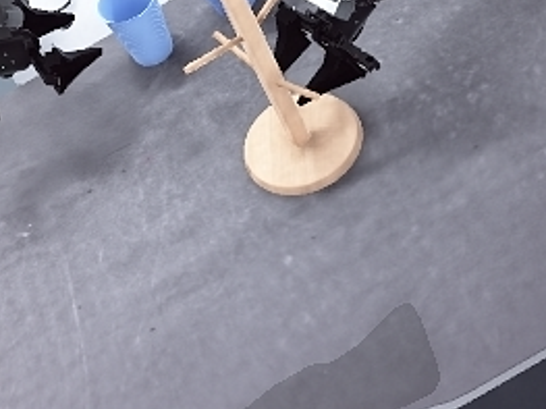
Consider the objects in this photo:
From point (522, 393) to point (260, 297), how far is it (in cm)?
82.9

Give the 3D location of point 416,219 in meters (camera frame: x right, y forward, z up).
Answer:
(0.173, 1.815, -0.018)

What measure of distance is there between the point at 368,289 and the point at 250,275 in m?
0.15

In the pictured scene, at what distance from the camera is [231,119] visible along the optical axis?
199.3 centimetres

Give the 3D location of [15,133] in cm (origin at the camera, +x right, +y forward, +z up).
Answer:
(-36.6, 209.9, 10.1)

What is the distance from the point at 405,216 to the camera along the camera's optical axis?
5.974ft

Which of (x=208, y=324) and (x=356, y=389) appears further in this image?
(x=208, y=324)

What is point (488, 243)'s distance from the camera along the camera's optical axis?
5.790ft

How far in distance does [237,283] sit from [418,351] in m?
0.26

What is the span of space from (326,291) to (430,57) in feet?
1.19

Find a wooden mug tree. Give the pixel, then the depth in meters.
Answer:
[324, 133], 1.910 meters

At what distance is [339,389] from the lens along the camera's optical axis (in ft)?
5.62

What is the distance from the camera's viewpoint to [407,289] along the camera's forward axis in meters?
1.76

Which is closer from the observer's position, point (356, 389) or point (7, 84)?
point (356, 389)

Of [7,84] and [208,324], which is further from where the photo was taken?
[7,84]

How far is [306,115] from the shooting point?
1.94 m

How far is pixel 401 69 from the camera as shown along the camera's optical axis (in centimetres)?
195.3

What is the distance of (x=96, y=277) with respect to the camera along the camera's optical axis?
191.1 centimetres
